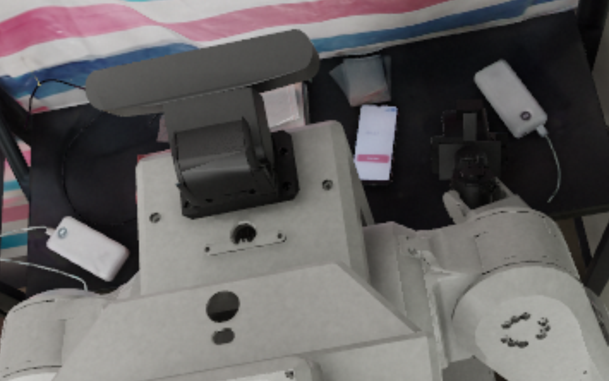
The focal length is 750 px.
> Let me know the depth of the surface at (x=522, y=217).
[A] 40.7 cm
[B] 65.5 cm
[B]
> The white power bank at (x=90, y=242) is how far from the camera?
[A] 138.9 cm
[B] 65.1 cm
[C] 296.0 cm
[A]
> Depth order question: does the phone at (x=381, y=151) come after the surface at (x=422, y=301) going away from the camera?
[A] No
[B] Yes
[B]
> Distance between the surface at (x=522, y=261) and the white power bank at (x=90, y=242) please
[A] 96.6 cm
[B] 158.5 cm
[A]
